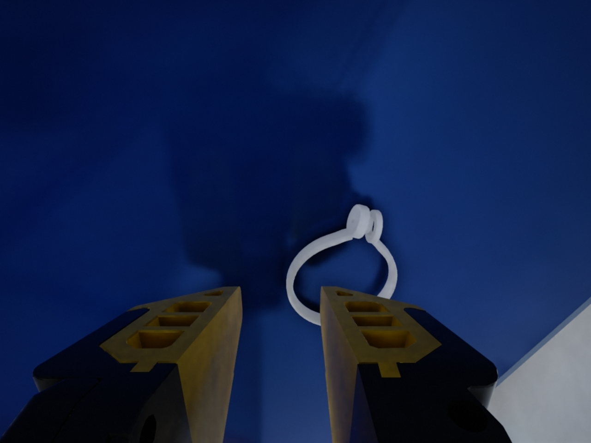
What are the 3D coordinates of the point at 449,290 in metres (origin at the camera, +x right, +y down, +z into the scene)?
(0.066, 0.030, 0.155)

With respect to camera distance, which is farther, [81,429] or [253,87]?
[253,87]

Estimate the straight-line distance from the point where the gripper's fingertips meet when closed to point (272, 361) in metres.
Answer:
0.049

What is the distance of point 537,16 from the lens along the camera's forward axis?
10.5 cm

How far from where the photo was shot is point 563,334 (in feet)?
0.570

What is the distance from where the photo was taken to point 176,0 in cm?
9.5

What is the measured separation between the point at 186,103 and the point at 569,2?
11.5cm

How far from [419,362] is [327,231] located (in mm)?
71

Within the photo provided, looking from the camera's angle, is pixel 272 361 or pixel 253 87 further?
pixel 272 361

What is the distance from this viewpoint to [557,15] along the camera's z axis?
0.106 metres

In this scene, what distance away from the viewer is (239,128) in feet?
0.370

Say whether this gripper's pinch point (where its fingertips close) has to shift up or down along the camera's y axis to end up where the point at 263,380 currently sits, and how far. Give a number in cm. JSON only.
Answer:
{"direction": "down", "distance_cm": 4.7}

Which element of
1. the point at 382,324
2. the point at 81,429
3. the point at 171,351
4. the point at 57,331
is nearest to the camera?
the point at 81,429

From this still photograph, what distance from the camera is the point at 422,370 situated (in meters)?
0.066

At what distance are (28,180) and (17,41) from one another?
0.134 feet

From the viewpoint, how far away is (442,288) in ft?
0.504

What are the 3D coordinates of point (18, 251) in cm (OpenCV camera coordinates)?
(-9.6, 1.1, 12.6)

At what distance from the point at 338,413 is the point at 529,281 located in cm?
11.2

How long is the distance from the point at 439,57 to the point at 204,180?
0.082 meters

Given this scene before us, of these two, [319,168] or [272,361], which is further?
[272,361]

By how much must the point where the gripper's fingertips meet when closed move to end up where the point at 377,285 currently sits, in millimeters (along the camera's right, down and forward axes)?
(39, -2, 18)

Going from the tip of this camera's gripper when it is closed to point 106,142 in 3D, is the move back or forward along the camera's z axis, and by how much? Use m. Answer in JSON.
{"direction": "back", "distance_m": 0.021}

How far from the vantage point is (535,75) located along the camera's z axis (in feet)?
0.373

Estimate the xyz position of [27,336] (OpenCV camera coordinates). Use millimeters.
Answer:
(-107, 46, 145)

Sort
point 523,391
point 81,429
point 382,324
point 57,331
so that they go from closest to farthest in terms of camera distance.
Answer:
point 81,429 < point 382,324 < point 57,331 < point 523,391

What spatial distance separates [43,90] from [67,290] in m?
0.073

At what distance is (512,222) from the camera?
14.0cm
